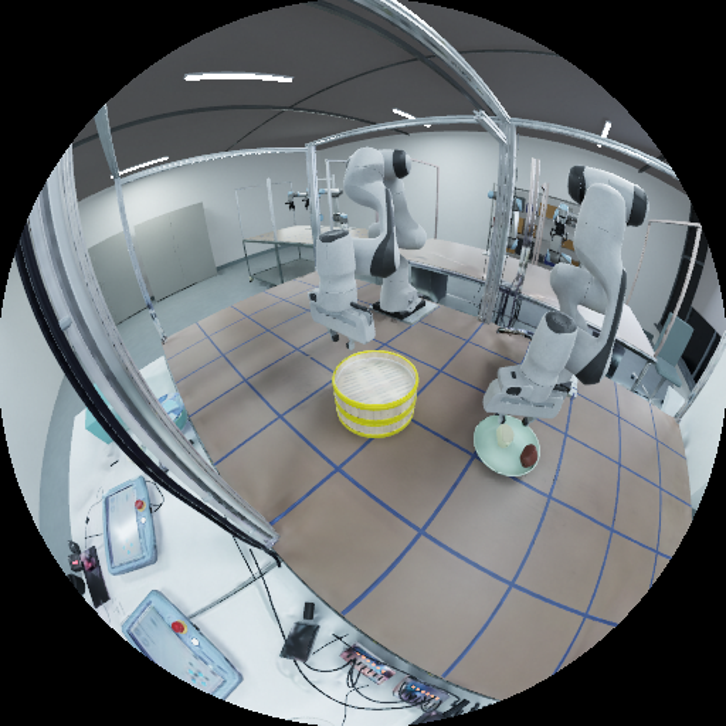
Seen from the camera, the spot at (x=277, y=343) lies at a depth of 99.8cm.
Of the spot at (x=379, y=238) and the spot at (x=240, y=366), the shallower in depth is the spot at (x=379, y=238).
Measured from the camera, the spot at (x=607, y=419) is 58.4cm away.
distance from the spot at (x=331, y=532) to the spot at (x=295, y=417) is roughly 34.5cm
In this image, the depth of the spot at (x=295, y=417) is roughly 69.3cm.
Of the spot at (x=271, y=393) and the spot at (x=331, y=532), the one sitting further away is the spot at (x=271, y=393).
The estimated distance from the spot at (x=379, y=238) to the spot at (x=240, y=366) is 68.5cm.
